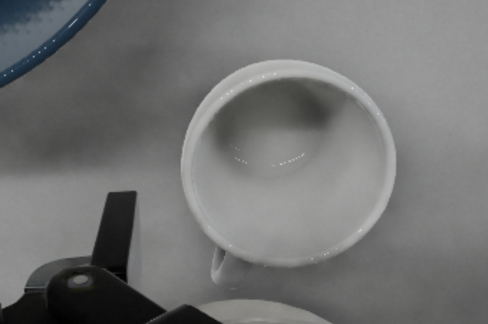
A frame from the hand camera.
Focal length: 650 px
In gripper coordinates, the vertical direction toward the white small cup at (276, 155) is down.
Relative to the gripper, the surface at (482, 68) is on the right.
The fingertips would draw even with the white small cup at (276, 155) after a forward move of 64 millimetres.
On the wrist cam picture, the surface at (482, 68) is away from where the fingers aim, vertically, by 18 millimetres up.
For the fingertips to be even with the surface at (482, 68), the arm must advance 70 millimetres.
